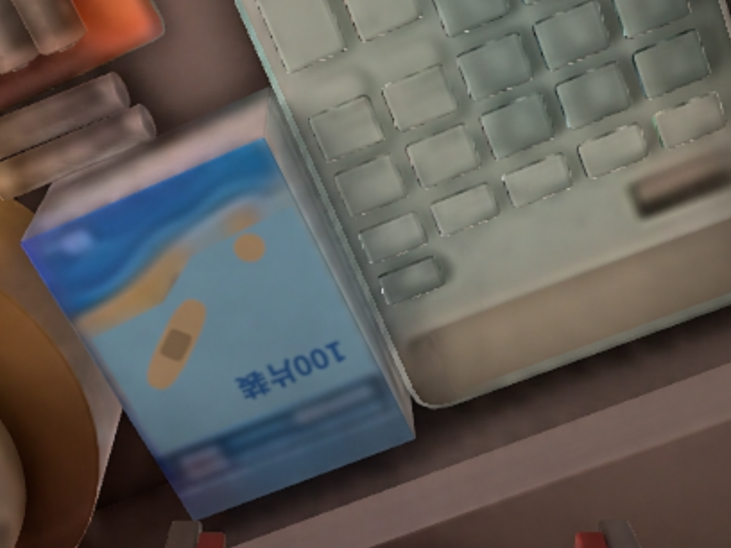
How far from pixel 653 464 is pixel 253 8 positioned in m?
0.16

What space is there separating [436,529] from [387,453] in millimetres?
116

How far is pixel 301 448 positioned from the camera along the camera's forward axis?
1.132ft

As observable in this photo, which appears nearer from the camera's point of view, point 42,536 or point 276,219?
point 276,219

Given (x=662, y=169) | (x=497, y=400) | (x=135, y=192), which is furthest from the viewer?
(x=497, y=400)

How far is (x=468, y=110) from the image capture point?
1.077ft

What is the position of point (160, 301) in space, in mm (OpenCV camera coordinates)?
(-55, 7, 323)

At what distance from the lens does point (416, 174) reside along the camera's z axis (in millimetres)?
333

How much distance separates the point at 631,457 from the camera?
0.24m

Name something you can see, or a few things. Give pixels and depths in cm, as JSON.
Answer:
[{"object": "loose battery", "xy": [67, 102], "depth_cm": 33.4}, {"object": "mint green calculator", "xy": [595, 144], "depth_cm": 32.9}]

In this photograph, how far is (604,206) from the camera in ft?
1.10

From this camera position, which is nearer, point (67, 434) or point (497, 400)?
point (67, 434)

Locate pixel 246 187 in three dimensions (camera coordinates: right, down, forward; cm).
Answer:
(-3.0, -2.2, 31.0)

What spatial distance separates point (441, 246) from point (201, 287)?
0.224ft

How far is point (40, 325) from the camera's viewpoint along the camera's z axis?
1.050ft

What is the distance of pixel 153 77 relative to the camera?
13.46 inches

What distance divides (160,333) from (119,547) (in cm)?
9.0

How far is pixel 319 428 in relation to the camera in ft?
1.12
